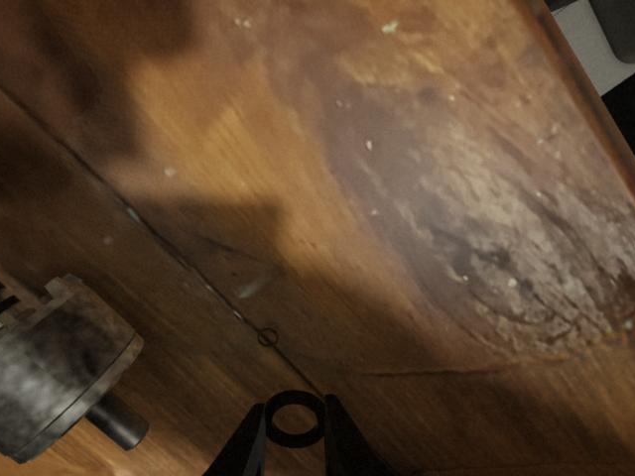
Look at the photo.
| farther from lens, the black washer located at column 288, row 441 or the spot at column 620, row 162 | the spot at column 620, row 162 |
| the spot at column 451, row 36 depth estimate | 0.12m |
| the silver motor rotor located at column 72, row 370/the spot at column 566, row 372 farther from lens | the spot at column 566, row 372 |
